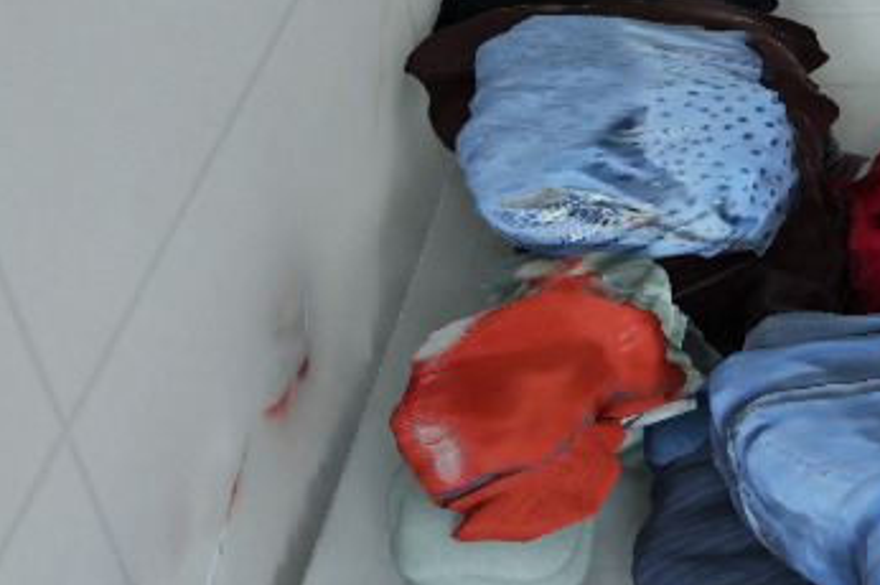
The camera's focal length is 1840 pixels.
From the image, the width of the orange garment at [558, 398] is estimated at 14.7 cm.
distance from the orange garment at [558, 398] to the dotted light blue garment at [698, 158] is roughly 18.0 cm
